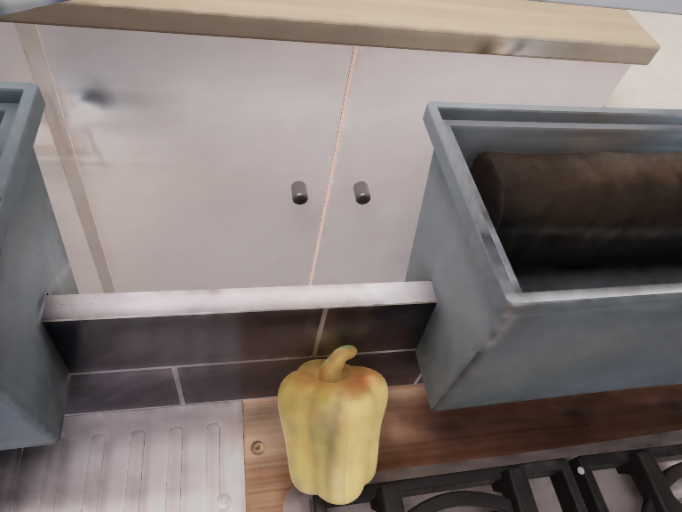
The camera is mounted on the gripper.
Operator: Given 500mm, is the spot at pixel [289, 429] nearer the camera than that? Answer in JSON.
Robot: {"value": true}
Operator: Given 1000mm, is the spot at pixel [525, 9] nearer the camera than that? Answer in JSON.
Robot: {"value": true}
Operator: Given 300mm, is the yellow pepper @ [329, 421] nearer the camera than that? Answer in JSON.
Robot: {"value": true}
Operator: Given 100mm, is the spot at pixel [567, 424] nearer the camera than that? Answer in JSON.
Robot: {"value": false}
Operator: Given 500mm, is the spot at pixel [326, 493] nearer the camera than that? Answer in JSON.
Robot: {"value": true}
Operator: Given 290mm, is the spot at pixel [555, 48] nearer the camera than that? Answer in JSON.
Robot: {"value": false}
